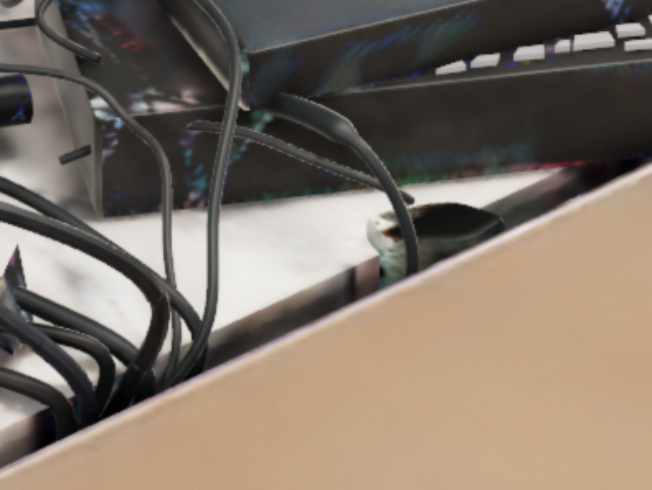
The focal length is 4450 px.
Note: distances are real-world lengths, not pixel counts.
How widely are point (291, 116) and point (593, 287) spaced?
0.10 m

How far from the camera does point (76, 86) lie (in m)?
1.35

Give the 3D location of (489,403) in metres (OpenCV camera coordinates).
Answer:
(0.046, 0.045, 1.252)

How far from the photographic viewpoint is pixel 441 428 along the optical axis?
1243 mm

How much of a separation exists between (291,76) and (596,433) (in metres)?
0.15

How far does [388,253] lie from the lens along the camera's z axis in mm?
1324

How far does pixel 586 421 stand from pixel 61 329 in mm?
150

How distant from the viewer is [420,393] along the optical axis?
49.42 inches

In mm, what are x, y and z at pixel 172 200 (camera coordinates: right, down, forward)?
(-46, -13, 1339)

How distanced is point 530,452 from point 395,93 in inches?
5.82

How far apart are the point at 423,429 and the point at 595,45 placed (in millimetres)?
164

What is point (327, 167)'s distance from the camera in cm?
130.6

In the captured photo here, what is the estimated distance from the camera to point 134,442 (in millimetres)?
1235

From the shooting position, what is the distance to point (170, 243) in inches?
50.98

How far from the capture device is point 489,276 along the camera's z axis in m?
1.30

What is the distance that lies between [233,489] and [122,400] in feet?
0.21

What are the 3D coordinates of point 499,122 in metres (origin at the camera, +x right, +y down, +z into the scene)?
(0.052, -0.037, 1.348)

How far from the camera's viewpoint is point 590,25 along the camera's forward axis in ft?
4.45
